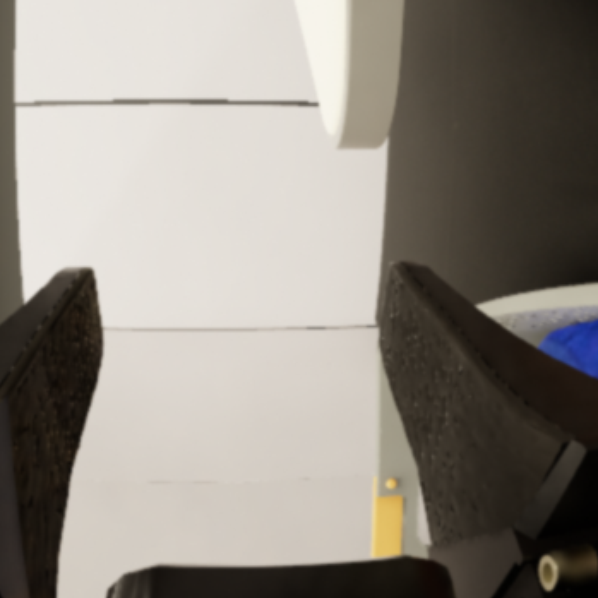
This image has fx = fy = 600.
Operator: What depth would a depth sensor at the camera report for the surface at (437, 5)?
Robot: About 753 millimeters
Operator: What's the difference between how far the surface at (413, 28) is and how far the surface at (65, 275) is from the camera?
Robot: About 742 millimeters
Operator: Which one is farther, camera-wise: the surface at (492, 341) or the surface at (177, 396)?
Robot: The surface at (177, 396)
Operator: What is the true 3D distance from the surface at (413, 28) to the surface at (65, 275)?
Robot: About 876 millimeters
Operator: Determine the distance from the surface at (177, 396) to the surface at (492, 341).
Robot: About 772 millimeters
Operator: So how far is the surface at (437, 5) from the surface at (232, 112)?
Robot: About 393 millimeters
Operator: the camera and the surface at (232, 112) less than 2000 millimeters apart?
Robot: Yes
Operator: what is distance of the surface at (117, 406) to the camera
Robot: About 781 millimeters
